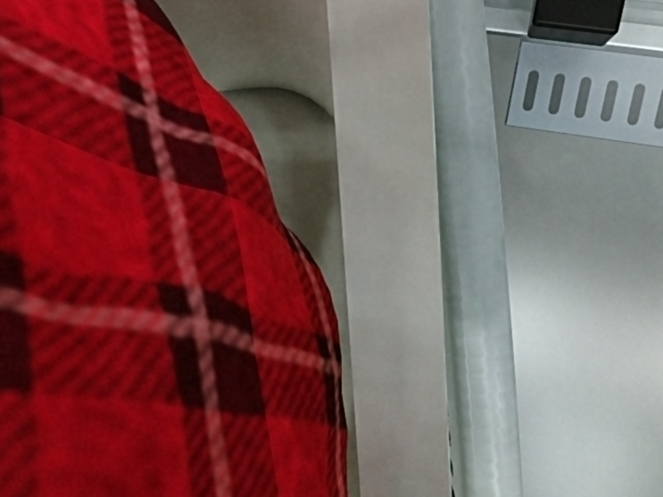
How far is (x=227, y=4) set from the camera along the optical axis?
188 millimetres

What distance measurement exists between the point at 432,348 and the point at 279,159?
0.19 meters

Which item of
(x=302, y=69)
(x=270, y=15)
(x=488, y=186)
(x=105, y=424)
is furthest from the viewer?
(x=302, y=69)

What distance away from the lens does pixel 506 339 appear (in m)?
0.16

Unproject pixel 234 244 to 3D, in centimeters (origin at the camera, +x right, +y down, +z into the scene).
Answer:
(-1.7, -0.1, 10.3)

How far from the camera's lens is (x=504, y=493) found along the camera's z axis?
0.16 m

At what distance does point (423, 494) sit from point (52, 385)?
0.189 feet

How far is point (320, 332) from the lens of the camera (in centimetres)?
12.5

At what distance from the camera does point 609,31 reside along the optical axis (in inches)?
8.15

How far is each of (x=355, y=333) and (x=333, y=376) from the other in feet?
0.11

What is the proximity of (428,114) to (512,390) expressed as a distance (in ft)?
0.34

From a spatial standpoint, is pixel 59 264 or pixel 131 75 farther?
pixel 131 75

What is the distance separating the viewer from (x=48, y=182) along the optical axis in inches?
3.41

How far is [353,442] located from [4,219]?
224 millimetres

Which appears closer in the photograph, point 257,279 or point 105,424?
point 105,424

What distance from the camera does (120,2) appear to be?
0.11m

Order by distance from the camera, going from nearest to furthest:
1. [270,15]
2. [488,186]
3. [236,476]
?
1. [236,476]
2. [488,186]
3. [270,15]

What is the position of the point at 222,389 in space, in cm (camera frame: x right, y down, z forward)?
(-1.7, 2.2, 9.3)

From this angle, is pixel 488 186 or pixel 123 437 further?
pixel 488 186

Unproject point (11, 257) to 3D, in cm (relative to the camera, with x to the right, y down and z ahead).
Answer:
(-4.2, 0.1, 7.9)

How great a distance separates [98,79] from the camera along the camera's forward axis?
0.10 meters

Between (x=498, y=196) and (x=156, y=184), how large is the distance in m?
0.09

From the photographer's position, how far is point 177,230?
96mm
